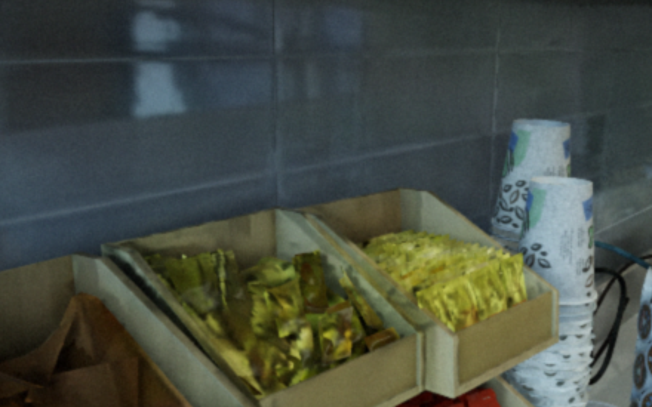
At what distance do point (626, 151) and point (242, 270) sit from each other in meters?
0.97

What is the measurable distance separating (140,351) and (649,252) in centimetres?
133.6

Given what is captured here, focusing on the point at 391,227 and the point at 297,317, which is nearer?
the point at 297,317

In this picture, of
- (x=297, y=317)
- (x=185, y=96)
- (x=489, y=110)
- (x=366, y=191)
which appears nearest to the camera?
(x=297, y=317)

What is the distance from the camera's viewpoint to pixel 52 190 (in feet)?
1.82

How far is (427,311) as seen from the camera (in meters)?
0.61

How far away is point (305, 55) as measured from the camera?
73.5 cm

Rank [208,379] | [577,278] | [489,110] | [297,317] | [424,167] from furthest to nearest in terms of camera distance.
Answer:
[489,110], [424,167], [577,278], [297,317], [208,379]

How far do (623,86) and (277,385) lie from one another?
104.3cm

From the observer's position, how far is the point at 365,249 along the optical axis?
2.374 ft

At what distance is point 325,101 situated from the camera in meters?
0.77

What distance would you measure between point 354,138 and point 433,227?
0.12m

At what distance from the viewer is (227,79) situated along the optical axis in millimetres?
665

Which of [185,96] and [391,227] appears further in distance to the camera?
[391,227]

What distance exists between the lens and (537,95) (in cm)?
111.5

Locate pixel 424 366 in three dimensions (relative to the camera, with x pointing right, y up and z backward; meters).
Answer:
(0.076, -0.126, -0.617)

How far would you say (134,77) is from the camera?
0.59 meters

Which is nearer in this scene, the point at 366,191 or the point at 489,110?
the point at 366,191

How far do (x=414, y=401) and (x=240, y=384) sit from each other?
0.24 m

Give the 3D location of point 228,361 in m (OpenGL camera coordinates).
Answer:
(-0.064, -0.105, -0.530)

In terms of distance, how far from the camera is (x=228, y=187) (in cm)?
68.2

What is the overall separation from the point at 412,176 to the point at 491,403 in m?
0.28

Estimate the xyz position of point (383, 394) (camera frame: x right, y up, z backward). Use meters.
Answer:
(0.042, -0.141, -0.590)
